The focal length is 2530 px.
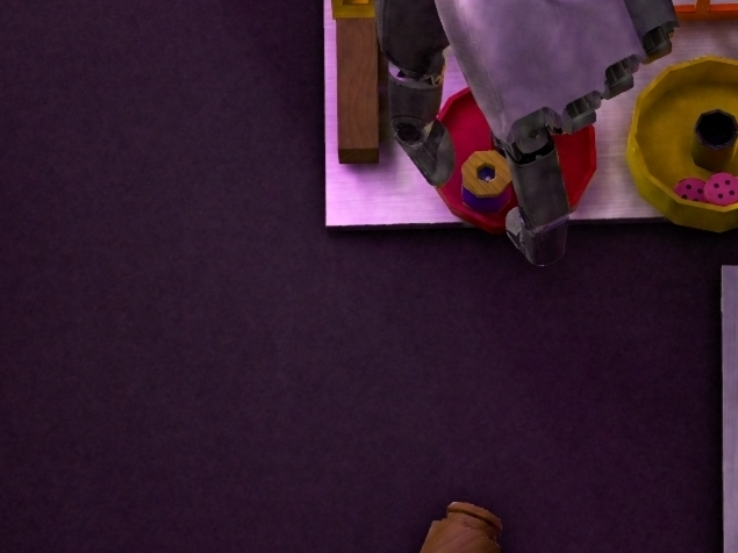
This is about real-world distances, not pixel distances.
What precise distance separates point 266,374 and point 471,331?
0.298 ft

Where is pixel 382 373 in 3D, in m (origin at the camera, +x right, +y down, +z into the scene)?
(0.006, 0.042, 1.093)

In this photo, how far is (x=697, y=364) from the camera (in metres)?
1.090

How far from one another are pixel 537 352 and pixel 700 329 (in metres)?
0.072

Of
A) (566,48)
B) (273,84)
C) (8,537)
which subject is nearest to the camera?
(566,48)

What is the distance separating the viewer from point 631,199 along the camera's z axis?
43.88 inches

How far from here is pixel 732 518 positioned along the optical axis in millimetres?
1049

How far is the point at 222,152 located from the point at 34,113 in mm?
89

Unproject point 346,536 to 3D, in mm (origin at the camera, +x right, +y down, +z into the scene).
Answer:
(-9, 109, 1065)

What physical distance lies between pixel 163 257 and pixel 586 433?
20.2 cm

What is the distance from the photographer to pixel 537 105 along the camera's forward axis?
37.85 inches

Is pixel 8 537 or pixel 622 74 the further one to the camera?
pixel 8 537

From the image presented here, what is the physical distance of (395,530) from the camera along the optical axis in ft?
3.494

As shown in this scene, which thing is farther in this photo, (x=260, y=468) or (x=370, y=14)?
(x=370, y=14)

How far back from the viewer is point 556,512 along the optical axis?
106.6 cm

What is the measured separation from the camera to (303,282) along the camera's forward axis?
1111mm

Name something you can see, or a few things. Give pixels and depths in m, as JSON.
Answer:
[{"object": "reel", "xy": [493, 163], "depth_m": 1.096}]

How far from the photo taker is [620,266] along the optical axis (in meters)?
1.109
